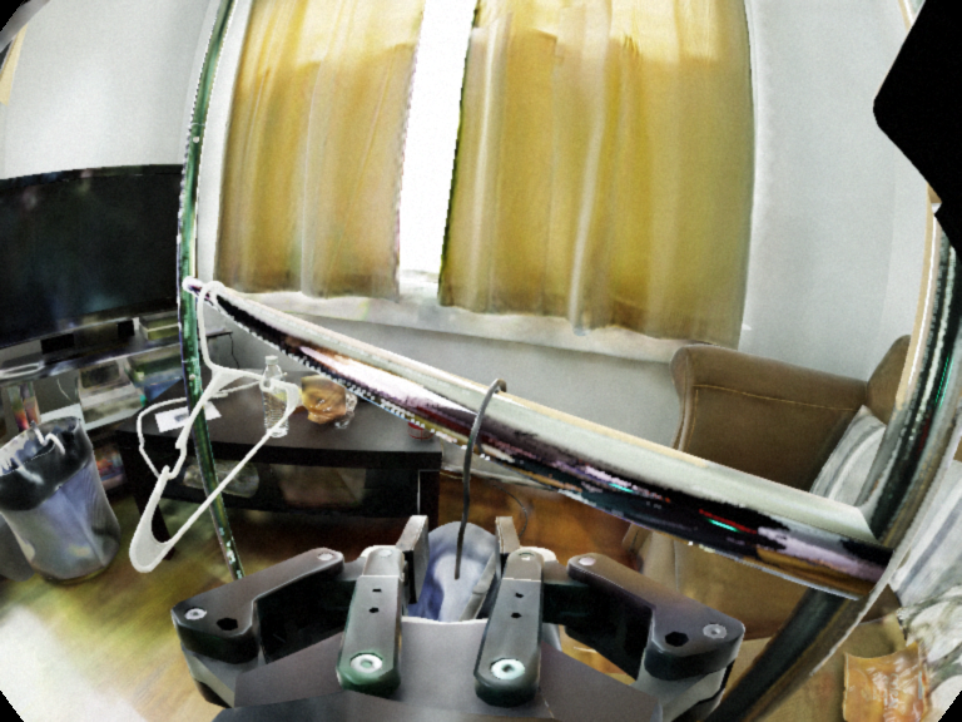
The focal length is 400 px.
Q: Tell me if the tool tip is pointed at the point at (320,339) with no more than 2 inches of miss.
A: No.
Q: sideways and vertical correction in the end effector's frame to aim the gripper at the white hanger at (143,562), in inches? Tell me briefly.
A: You'd move 12 inches to the left and 4 inches down.
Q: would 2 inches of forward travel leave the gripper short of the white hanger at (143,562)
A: Yes.
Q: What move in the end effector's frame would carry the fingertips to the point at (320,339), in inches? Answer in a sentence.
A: You'd move 3 inches to the left, 3 inches up and 1 inch forward.
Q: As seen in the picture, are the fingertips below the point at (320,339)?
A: Yes.
